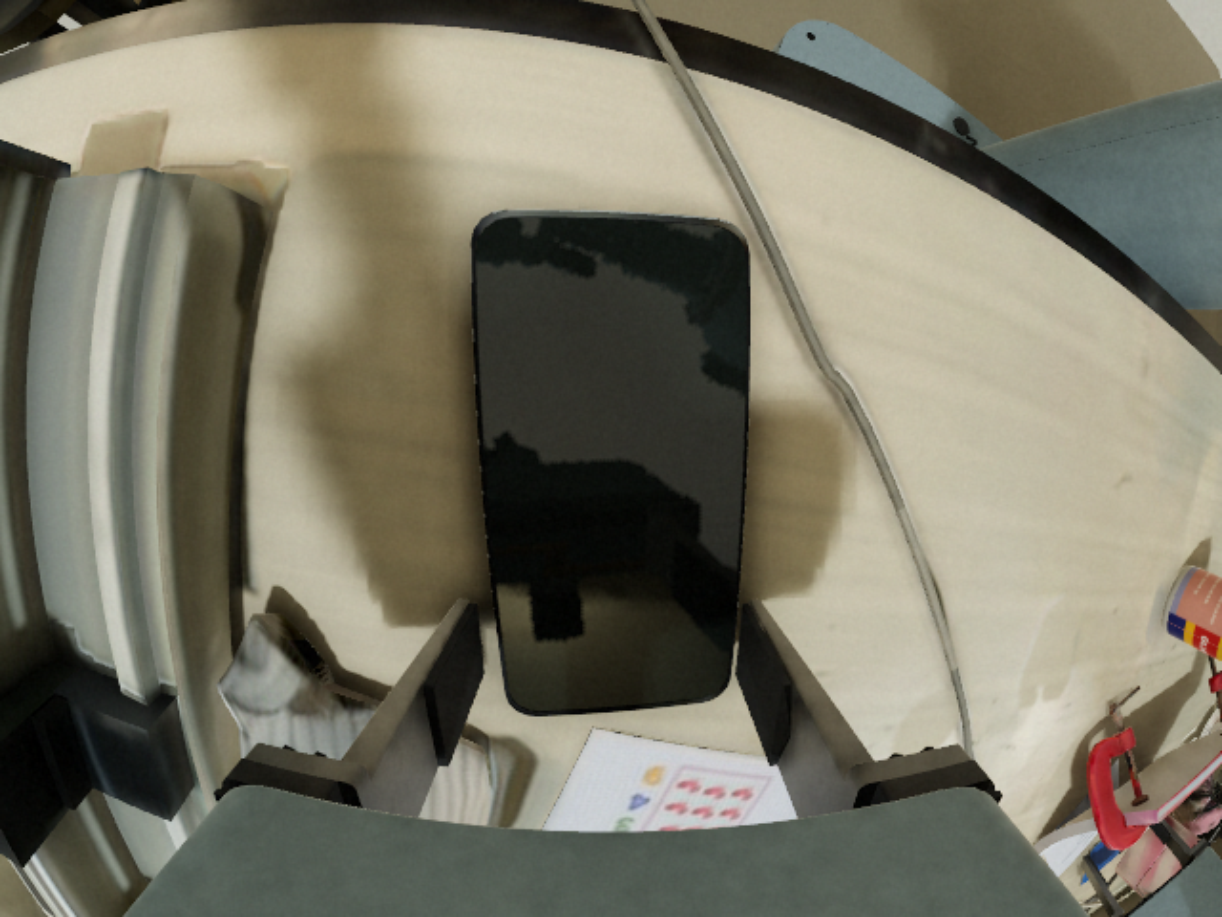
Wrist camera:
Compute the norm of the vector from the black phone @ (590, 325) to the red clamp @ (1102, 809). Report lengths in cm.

roughly 46.1 centimeters

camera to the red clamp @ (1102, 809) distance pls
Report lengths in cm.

roughly 22.1 centimeters

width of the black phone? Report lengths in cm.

roughly 8.4 centimeters

